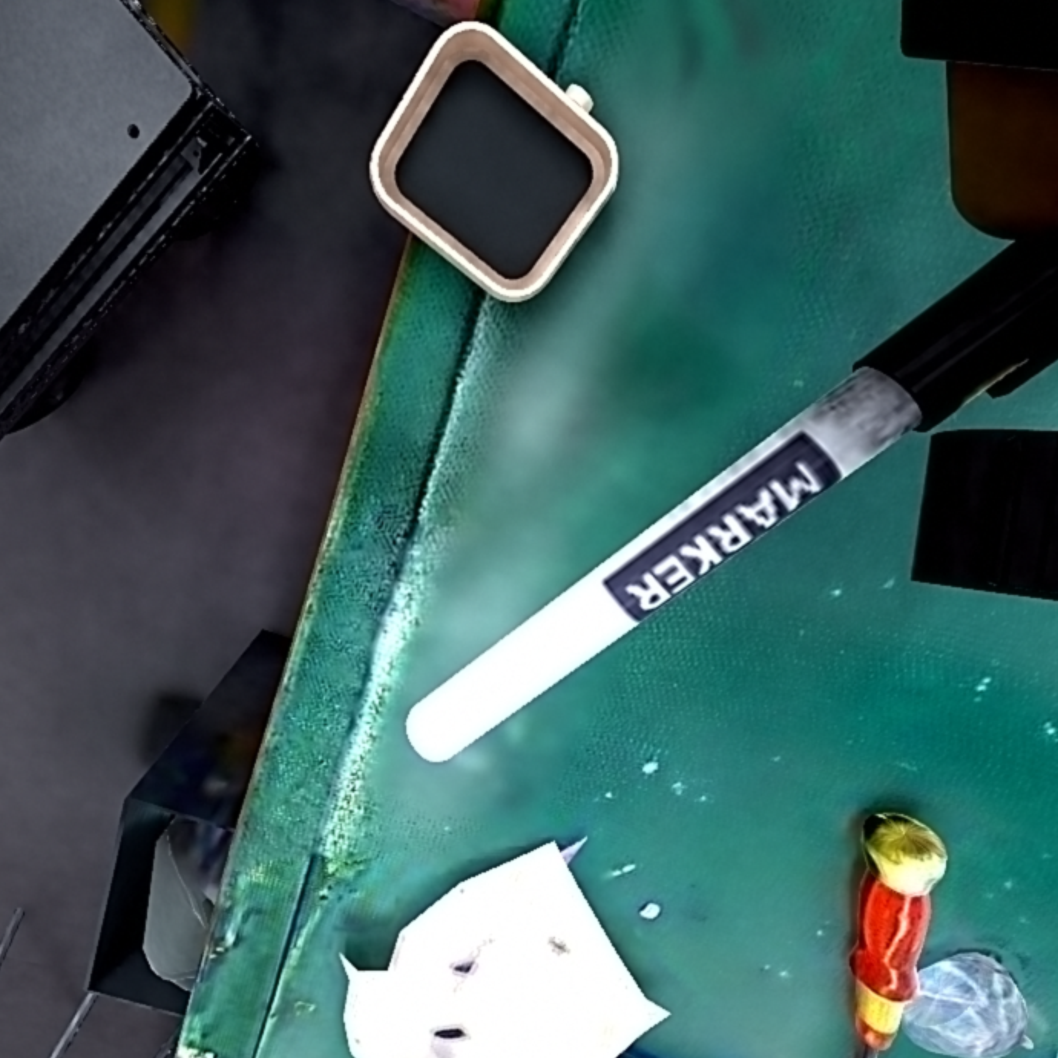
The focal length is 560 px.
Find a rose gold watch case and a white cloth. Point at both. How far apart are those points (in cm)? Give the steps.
Rose gold watch case: pixel (537, 166), depth ≈ 11.9 cm
White cloth: pixel (517, 991), depth ≈ 18.4 cm
Gap across the image ≈ 22.8 cm
Depth gap = 18.4 − 11.9 = 6.5 cm
Straight-line distance = √(gap across the image² + depth gap²) = √(22.8² + 6.5²) = 23.7 cm
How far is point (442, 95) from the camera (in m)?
0.116
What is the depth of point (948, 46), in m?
0.063
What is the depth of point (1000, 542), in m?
0.077
